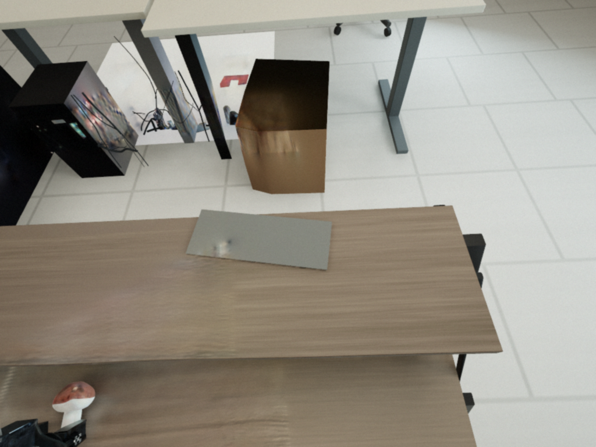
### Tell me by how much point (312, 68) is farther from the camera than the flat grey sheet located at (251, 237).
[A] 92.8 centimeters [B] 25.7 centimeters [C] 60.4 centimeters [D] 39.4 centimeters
A

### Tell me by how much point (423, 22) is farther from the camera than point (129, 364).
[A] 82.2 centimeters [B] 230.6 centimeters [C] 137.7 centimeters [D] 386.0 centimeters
A

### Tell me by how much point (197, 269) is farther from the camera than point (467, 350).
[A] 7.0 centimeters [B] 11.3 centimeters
A

